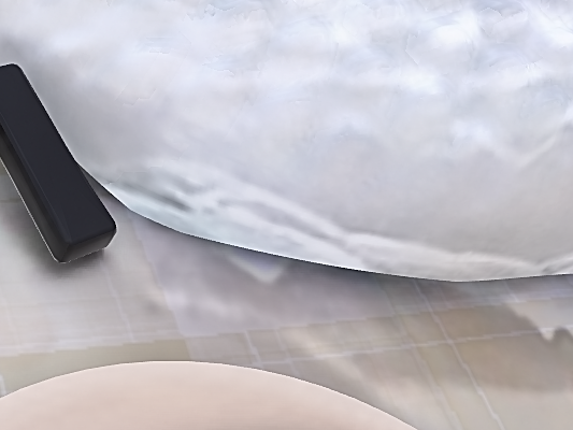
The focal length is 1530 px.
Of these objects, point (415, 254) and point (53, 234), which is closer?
point (53, 234)

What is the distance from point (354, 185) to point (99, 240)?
79 millimetres

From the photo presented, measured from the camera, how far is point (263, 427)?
41.4cm

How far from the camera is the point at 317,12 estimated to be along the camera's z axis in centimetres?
47.1

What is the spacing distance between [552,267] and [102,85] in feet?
0.536

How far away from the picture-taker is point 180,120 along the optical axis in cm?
46.9

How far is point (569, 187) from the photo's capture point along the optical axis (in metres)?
0.490

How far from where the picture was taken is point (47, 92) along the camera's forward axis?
0.492 metres

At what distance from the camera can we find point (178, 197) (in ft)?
1.576

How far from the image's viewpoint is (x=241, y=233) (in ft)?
1.584

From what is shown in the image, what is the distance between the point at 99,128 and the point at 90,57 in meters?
0.023

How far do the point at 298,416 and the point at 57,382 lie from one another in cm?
6.7

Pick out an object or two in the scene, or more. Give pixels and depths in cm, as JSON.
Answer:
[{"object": "black block", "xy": [43, 165], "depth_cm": 46.3}]

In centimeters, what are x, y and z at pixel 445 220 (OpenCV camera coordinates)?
(5.0, 0.2, 48.0)

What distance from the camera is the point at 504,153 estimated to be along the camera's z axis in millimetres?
474

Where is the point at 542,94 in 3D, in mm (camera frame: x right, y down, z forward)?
(79, -37, 474)

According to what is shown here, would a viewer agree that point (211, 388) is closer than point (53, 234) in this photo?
Yes

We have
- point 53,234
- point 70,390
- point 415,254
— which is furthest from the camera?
point 415,254
